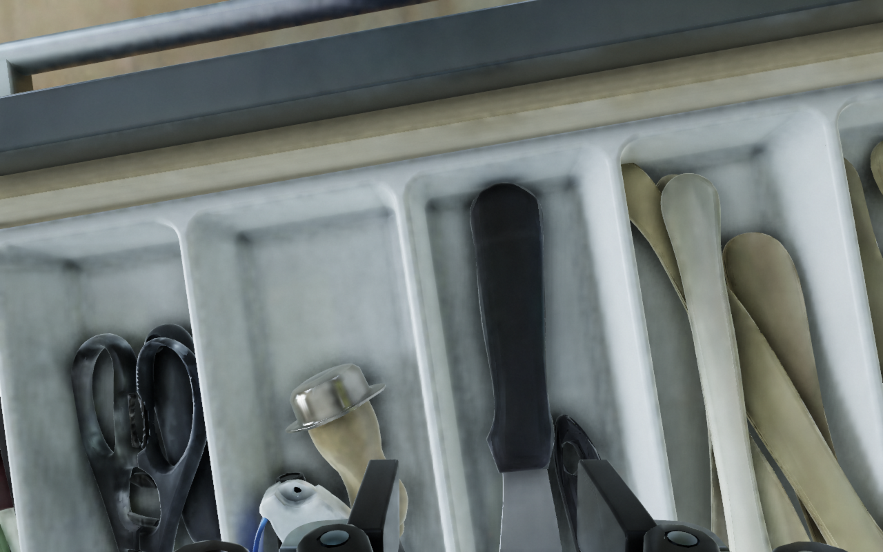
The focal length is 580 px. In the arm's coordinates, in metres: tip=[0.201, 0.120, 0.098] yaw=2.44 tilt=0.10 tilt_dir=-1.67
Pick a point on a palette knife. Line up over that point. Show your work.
Palette knife: pixel (514, 425)
Going straight down, the gripper lands at: (479, 390)
Offset right in the image ≈ 0.015 m
Offset up in the image ≈ -0.010 m
Image right, in the arm's axes = (cos(yaw), sin(yaw)) = (cos(2.44), sin(2.44)) = (-0.764, 0.645)
Image up, in the arm's axes = (-sin(yaw), cos(yaw)) = (-0.645, -0.764)
Move = offset right × image right + offset up × image up = 0.015 × (-0.764, 0.645) + (-0.010) × (-0.645, -0.764) = (-0.005, 0.017) m
Goal = tip + move = (0.201, 0.120) + (-0.005, 0.017) = (0.196, 0.137) m
Length of the move = √((-0.005)² + 0.017²) = 0.018 m
Lined up before the move (within 0.02 m)? 0.018 < 0.02, so yes
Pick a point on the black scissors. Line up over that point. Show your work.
Black scissors: pixel (114, 477)
Going straight down, the gripper lands at: (479, 390)
Offset right in the image ≈ -0.182 m
Offset up in the image ≈ -0.041 m
Image right, in the arm's axes = (cos(yaw), sin(yaw)) = (cos(2.44), sin(2.44)) = (-0.764, 0.645)
Image up, in the arm's axes = (-sin(yaw), cos(yaw)) = (-0.645, -0.764)
Move = offset right × image right + offset up × image up = -0.182 × (-0.764, 0.645) + (-0.041) × (-0.645, -0.764) = (0.165, -0.086) m
Goal = tip + move = (0.201, 0.120) + (0.165, -0.086) = (0.366, 0.034) m
Length of the move = √(0.165² + (-0.086)²) = 0.186 m
Lined up before the move (within 0.02 m)? 0.186 ≥ 0.02, so no
